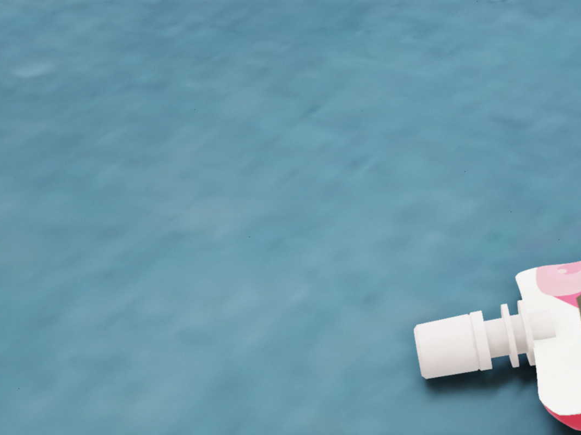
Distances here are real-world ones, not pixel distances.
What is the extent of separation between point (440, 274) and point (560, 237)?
0.038 metres

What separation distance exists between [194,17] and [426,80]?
11.1 cm

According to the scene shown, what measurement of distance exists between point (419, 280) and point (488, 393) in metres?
0.055

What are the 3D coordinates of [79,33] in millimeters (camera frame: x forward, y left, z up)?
(638, 82, 71)

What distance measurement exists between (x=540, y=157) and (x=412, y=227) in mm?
53

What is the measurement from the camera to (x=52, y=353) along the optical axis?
468 millimetres

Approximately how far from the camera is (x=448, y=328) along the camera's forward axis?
426mm

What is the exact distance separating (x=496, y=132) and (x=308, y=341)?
11.8 centimetres

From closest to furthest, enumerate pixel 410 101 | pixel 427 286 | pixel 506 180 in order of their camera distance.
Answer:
pixel 427 286 → pixel 506 180 → pixel 410 101

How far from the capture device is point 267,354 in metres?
0.455

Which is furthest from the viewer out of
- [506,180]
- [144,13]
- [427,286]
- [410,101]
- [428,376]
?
[144,13]

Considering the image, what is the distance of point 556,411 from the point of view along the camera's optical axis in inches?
15.58

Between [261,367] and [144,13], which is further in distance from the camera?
[144,13]

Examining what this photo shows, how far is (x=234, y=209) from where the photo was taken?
0.519m

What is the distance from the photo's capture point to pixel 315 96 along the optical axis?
57.2 cm

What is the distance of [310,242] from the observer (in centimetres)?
49.8

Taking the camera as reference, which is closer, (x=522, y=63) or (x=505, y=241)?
(x=505, y=241)

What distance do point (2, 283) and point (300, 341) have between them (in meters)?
0.101

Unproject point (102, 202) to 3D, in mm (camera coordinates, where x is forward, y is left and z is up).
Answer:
(533, 61, 5)

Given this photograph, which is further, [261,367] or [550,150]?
[550,150]

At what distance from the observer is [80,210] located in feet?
1.741

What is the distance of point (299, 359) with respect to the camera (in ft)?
1.481

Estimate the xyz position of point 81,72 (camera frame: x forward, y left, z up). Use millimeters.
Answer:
(611, 77, 54)
